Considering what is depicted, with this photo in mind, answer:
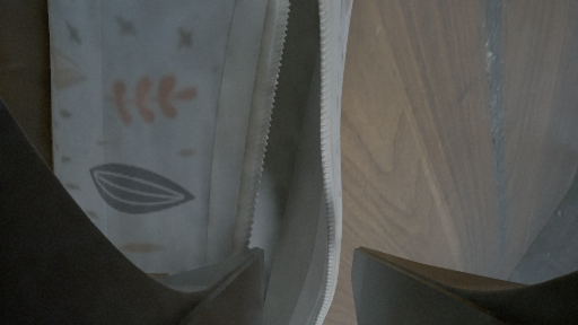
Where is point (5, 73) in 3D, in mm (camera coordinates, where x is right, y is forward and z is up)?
(-58, 91, 18)

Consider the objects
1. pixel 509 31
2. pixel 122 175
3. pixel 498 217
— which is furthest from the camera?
pixel 498 217

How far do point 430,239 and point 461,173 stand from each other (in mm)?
64

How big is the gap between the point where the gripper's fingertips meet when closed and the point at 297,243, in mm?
58

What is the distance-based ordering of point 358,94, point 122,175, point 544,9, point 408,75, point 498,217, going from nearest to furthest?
point 122,175, point 358,94, point 408,75, point 544,9, point 498,217

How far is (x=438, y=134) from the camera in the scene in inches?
10.79

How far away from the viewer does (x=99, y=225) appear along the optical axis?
0.104 m

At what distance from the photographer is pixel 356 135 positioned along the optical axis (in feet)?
0.668

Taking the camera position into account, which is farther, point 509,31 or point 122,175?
point 509,31

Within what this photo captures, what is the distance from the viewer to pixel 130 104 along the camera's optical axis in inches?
3.49

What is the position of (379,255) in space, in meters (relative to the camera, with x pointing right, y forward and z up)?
(0.019, 0.094, -0.019)

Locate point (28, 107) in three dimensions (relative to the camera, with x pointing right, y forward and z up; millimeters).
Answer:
(-57, 97, 12)

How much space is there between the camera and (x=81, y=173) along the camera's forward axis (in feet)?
0.328

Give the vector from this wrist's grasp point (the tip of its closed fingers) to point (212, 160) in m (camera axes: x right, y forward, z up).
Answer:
(-0.022, -0.021, 0.027)

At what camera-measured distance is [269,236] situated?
189 mm

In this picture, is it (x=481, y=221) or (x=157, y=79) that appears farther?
(x=481, y=221)

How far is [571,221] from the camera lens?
918 millimetres

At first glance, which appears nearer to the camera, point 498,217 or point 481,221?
point 481,221

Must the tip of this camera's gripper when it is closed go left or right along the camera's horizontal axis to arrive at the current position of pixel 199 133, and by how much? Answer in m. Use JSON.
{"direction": "left", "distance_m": 0.024}

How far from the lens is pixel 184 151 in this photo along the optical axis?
0.096 metres

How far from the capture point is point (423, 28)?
201 millimetres

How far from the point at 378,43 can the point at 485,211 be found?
0.350 meters

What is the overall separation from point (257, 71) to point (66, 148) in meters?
0.046

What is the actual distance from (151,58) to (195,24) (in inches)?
0.41

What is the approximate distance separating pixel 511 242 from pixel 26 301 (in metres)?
0.789

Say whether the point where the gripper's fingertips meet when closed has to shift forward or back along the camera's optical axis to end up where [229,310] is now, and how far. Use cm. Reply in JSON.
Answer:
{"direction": "back", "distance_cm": 5.7}
